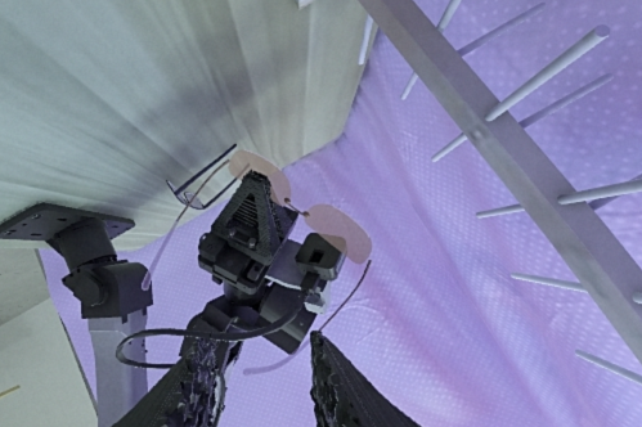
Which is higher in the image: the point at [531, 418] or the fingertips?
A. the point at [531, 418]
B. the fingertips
B
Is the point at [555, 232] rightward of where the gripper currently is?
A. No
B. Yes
B
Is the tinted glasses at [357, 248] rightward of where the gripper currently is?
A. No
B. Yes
B
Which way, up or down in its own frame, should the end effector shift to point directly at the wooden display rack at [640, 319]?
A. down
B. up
A
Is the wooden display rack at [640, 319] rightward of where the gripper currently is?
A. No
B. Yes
B
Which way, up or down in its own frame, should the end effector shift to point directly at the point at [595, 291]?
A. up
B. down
B
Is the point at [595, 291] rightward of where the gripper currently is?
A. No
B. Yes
B
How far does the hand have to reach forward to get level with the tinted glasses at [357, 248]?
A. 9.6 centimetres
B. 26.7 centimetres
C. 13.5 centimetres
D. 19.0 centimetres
C
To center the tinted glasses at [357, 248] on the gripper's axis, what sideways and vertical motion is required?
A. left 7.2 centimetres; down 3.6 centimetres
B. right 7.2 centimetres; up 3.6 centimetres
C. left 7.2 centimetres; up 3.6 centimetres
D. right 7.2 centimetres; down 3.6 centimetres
D
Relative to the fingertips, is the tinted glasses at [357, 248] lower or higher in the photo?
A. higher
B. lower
A
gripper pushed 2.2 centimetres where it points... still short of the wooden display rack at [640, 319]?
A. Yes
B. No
A
